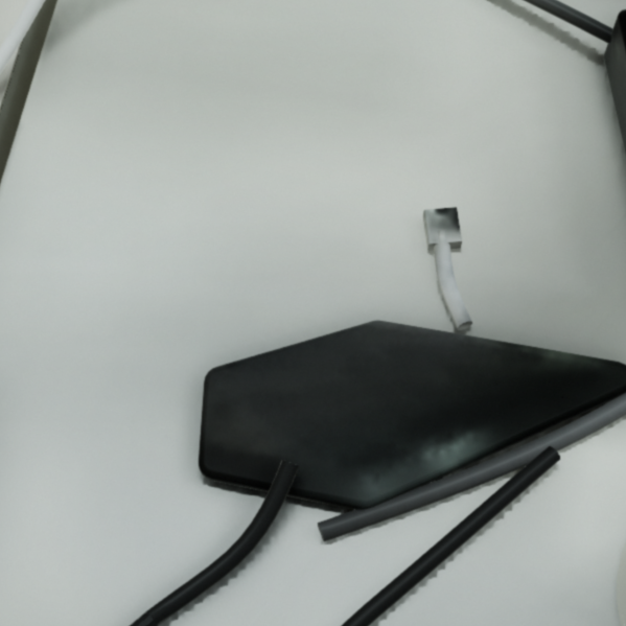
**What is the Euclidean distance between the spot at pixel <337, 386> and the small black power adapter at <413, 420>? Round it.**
3 cm

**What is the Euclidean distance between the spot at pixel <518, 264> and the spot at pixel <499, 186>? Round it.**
3 cm

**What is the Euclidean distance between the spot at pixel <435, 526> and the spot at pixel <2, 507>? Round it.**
14 cm

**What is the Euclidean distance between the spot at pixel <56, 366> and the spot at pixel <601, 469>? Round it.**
19 cm

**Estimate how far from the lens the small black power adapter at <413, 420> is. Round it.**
41 cm

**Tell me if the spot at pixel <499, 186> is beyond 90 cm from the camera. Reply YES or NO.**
NO

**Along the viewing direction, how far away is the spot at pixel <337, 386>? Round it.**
42 cm

